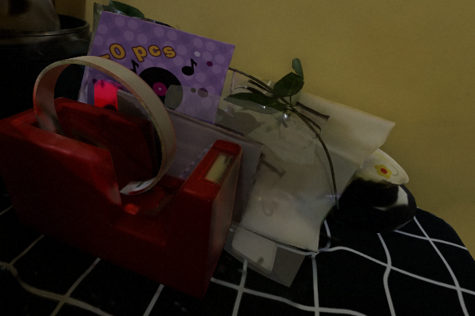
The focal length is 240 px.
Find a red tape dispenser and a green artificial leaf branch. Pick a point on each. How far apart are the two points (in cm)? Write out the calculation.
Red tape dispenser: at (112, 150), depth ≈ 15.8 cm
Green artificial leaf branch: at (281, 88), depth ≈ 18.7 cm
Gap across the image ≈ 12.6 cm
Depth gap = 18.7 - 15.8 = 2.9 cm
Distance = √(gap across the image² + depth gap²) = √(12.6² + 2.9²) = 12.9 cm
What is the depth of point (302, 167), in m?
0.18
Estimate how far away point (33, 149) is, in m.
0.12
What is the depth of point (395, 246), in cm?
18.1
